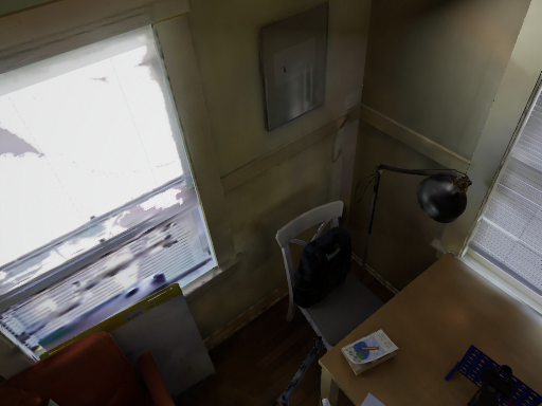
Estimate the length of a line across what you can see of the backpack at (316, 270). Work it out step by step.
Actual span ≈ 39.8 cm
Endpoints: (294, 289), (352, 241)
Span in pixels = √((352 − 294)² + (289 − 241)²) = 75 px
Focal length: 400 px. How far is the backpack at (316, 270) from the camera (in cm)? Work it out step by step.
Distance = focal length × actual span ÷ span in pixels = 400 × 39.8 ÷ 75 = 212.3 cm
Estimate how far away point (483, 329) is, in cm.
176.4
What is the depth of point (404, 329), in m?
1.79
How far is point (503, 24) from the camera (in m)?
1.37
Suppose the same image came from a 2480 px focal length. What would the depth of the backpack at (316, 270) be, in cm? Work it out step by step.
Distance = focal length × actual span ÷ span in pixels = 2480 × 39.8 ÷ 75 = 1316.1 cm
